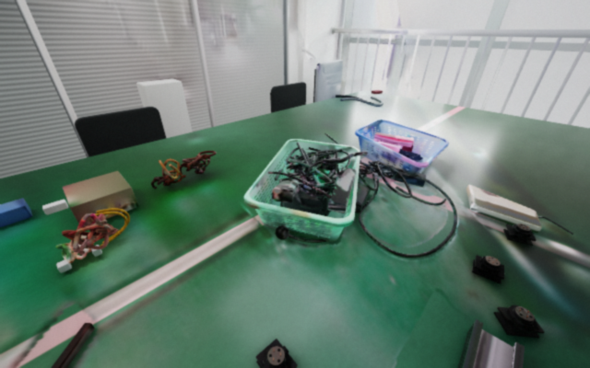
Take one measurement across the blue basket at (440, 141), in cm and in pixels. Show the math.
True span ≈ 32.4 cm
Opposite edges: (355, 132), (434, 159)
Span in pixels = sqrt((434 - 355)^2 + (159 - 132)^2) = 83 px
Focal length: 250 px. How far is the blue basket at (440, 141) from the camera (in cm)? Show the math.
Depth = focal length * true span / span in pixels = 250 * 32.4 / 83 = 97.6 cm
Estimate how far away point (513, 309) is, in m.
0.448
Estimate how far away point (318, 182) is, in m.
0.644
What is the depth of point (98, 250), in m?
0.567
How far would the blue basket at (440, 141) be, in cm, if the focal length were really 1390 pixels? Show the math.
Depth = focal length * true span / span in pixels = 1390 * 32.4 / 83 = 542.6 cm
